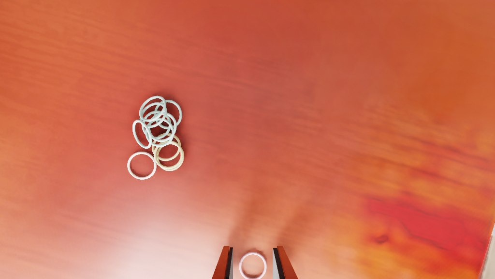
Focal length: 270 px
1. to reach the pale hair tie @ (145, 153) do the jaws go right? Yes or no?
no
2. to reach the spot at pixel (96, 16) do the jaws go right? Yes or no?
no
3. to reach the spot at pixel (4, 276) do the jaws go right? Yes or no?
no
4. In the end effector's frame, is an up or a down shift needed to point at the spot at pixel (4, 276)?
down
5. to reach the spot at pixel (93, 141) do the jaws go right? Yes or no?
no
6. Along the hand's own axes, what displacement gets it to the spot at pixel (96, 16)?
left: 0.112 m, up: 0.174 m, forward: 0.008 m
